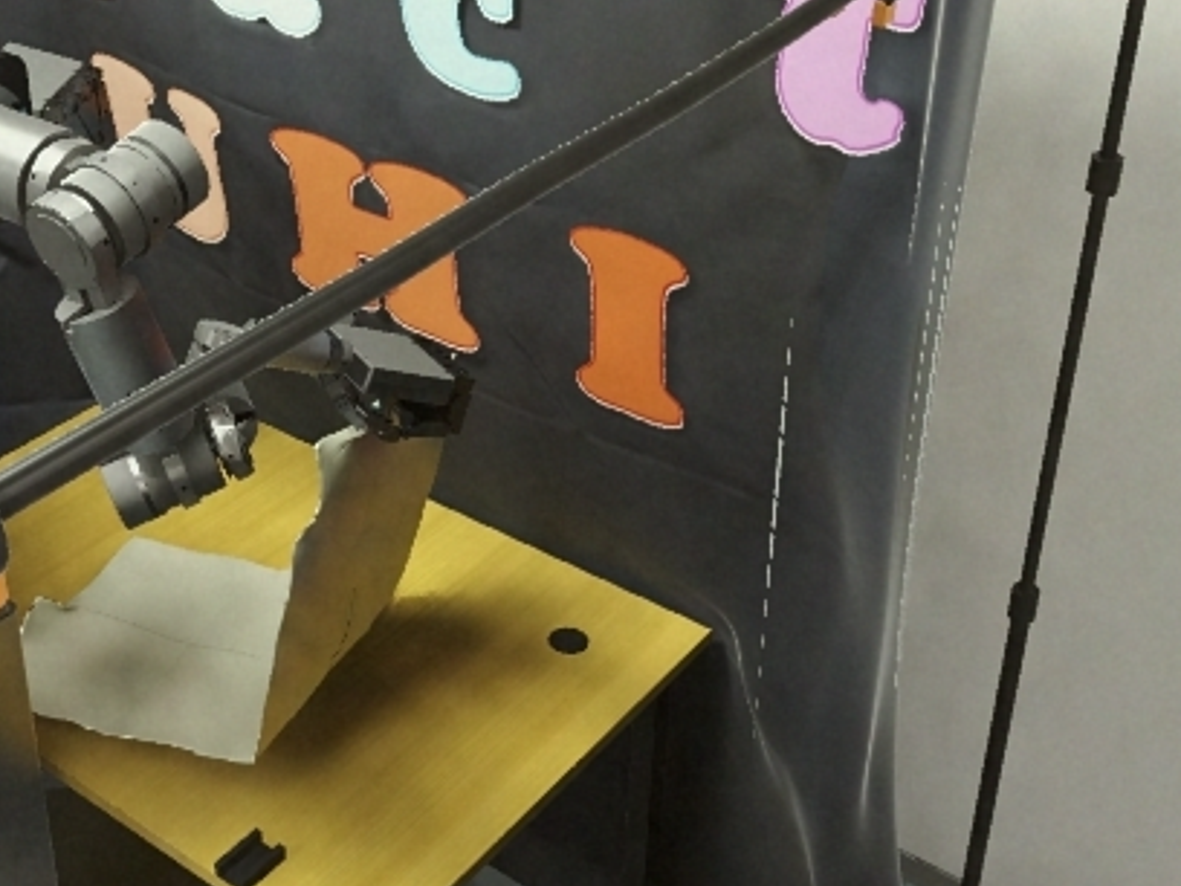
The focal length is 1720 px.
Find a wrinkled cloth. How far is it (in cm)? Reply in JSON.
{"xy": [221, 696], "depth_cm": 238.6}
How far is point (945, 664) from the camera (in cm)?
284.3
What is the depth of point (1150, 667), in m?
2.59
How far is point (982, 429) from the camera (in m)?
2.63
